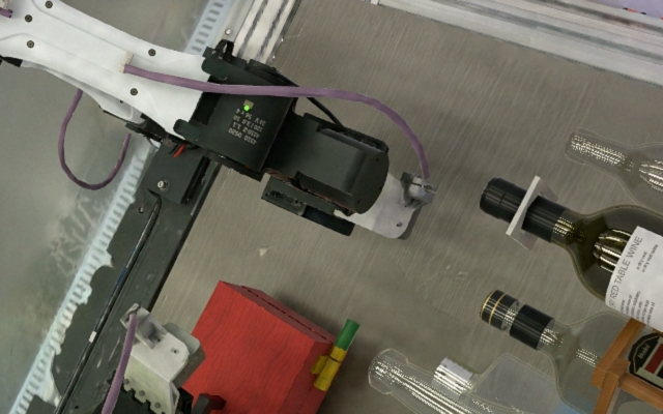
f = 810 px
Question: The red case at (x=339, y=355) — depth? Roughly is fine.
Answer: Its depth is about 82 centimeters.

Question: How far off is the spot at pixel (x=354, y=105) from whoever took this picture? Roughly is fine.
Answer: Its depth is about 96 centimeters.

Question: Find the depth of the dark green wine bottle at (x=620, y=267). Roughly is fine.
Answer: Its depth is about 54 centimeters.

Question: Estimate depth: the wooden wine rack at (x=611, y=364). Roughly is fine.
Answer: 55 centimeters or so.

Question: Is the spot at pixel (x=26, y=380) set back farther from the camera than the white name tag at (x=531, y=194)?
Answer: yes

